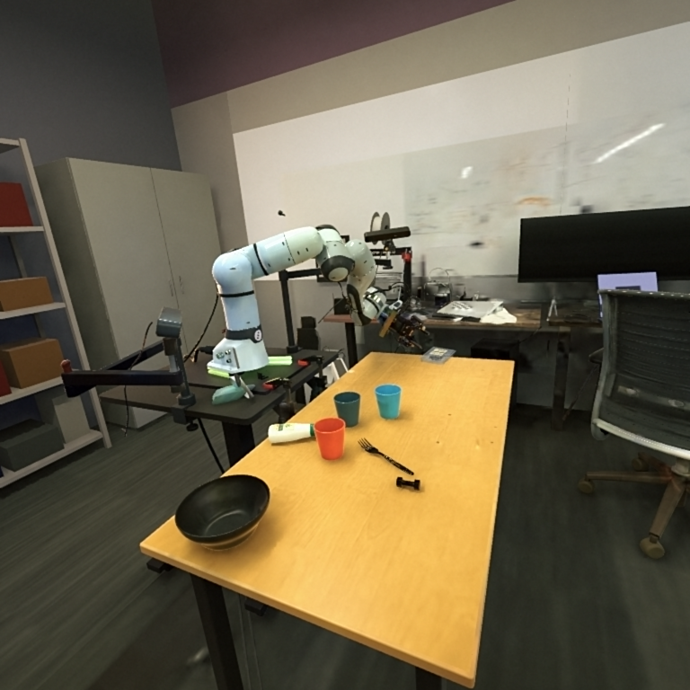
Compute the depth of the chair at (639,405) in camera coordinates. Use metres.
About 1.412 meters
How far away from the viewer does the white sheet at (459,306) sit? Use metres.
About 2.304 meters
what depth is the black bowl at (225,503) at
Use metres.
About 0.780 meters
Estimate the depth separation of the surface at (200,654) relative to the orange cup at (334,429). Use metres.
About 0.266 meters
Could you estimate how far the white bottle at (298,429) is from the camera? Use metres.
About 1.025 meters
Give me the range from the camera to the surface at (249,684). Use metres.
About 1.137 meters
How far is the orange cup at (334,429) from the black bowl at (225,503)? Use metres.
About 0.312 meters
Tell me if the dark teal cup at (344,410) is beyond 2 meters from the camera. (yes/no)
No
